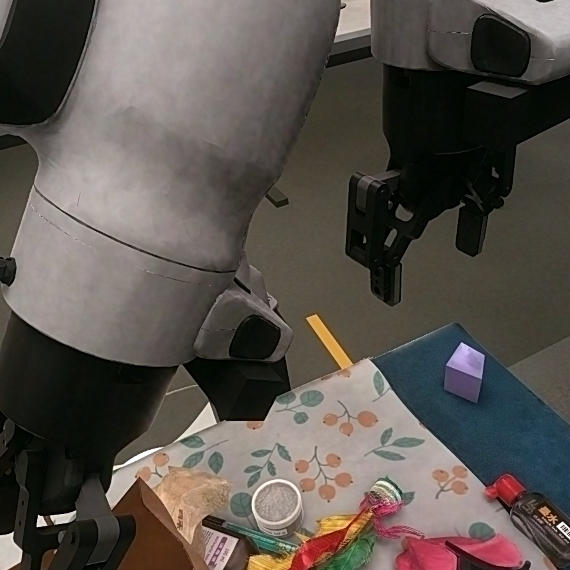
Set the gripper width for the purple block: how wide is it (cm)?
About 4.9 centimeters across.
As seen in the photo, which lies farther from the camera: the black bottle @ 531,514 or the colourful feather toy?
Probably the black bottle.
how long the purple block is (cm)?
Best guess, 7.2 centimeters.
